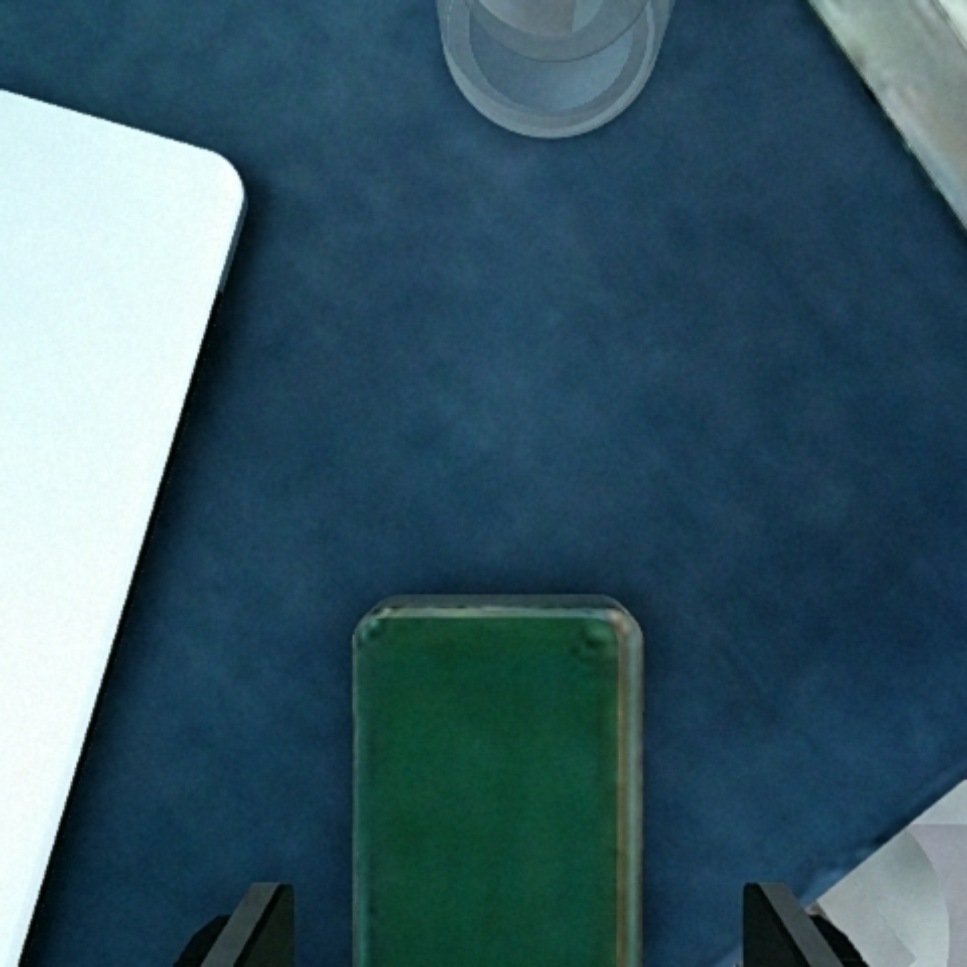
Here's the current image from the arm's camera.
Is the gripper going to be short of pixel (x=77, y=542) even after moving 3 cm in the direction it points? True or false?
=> True
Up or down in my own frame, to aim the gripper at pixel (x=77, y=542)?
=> Up
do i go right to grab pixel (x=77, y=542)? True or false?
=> False
